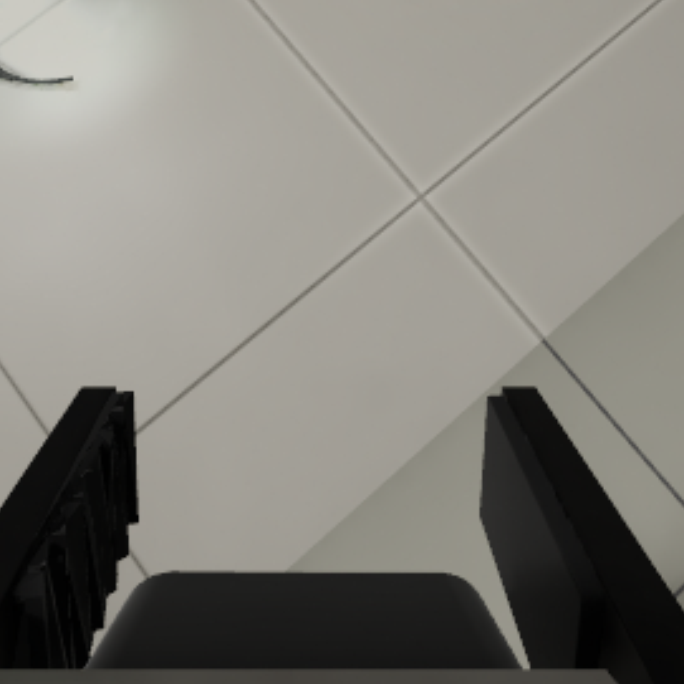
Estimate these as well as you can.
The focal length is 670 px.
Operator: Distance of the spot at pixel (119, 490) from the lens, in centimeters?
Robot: ~13.0 centimeters
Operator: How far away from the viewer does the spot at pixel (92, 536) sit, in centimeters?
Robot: ~11.4 centimeters
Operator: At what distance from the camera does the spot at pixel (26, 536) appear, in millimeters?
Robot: ~98 millimeters
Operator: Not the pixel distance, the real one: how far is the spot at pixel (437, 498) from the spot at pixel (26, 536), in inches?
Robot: ~22.8 inches
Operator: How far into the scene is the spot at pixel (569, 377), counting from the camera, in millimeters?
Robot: ~656 millimeters
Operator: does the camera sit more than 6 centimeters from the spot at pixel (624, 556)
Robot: yep
